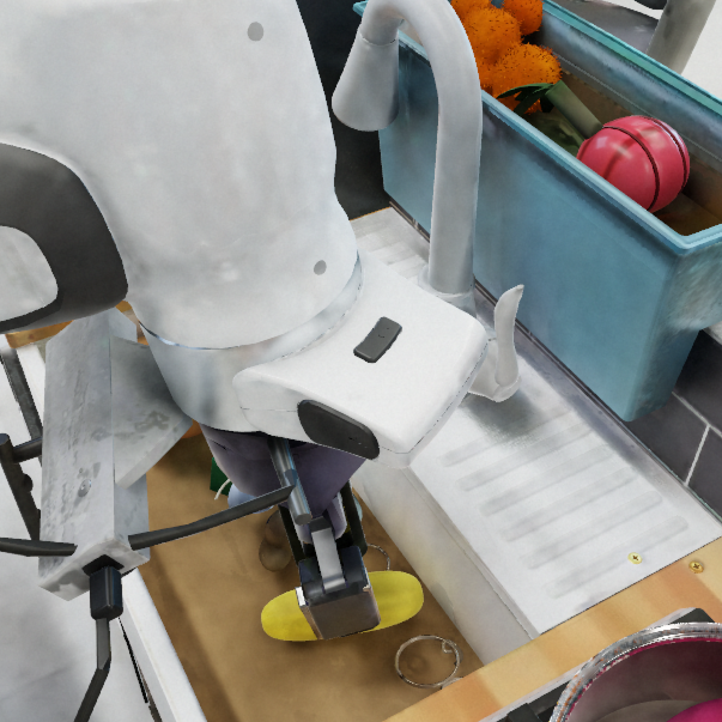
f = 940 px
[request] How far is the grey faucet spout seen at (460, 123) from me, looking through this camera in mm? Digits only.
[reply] 426
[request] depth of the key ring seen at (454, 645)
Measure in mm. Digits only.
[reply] 530
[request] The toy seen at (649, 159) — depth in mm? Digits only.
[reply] 432
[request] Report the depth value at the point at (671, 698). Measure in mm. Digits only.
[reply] 364
